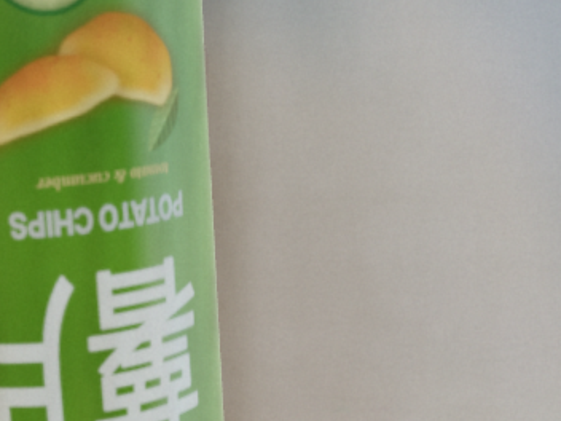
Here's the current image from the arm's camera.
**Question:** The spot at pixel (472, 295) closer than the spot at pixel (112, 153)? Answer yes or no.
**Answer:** No

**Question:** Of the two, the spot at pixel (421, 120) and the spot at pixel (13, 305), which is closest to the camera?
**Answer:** The spot at pixel (13, 305)

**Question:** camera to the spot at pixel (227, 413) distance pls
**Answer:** Around 28.7 centimeters

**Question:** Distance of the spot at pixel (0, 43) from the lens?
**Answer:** Around 19.9 centimeters

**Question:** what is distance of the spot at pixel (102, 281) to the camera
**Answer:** Around 21.0 centimeters

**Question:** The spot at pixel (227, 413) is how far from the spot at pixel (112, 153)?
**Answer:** Around 10.1 centimeters

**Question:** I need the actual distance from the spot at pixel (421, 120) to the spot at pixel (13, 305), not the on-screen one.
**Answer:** Around 11.4 centimeters

